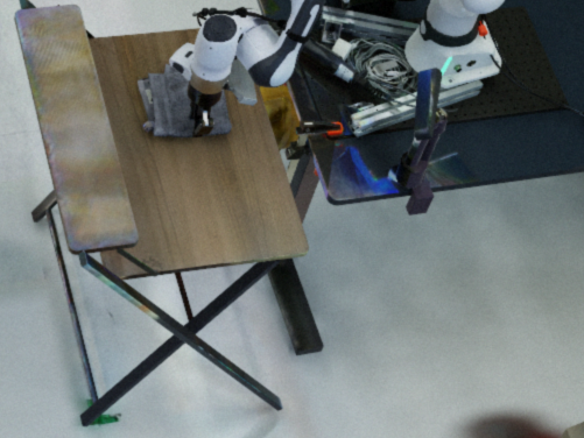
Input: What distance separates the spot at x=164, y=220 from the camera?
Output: approx. 424 centimetres
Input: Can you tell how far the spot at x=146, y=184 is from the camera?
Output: approx. 428 centimetres
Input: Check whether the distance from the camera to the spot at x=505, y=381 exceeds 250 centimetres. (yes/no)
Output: yes
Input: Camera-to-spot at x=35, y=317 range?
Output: approx. 486 centimetres
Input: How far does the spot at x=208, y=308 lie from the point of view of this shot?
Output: approx. 442 centimetres
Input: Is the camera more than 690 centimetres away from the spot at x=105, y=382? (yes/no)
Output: no
